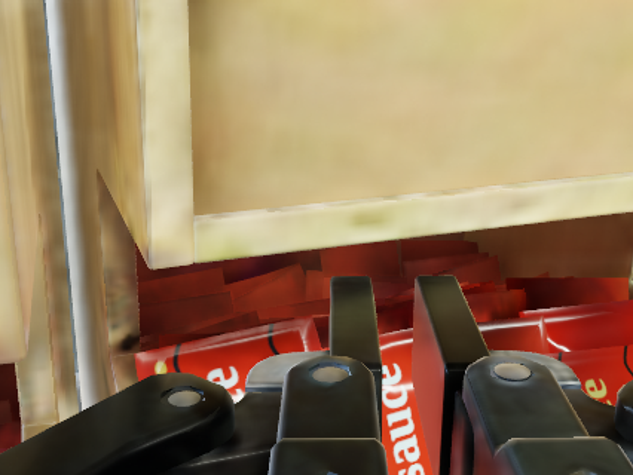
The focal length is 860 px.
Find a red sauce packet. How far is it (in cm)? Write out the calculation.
Position in the image: (565, 331)
Endpoints: (581, 304), (586, 350)
Span in the image = √((586 − 581)² + (350 − 304)²) = 46 px
Actual span ≈ 1.3 cm
Depth = focal length × actual span / span in the image = 860 × 1.3 / 46 = 24.3 cm
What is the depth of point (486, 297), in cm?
24.3
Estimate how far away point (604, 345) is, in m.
0.25
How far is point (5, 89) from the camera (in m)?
0.11
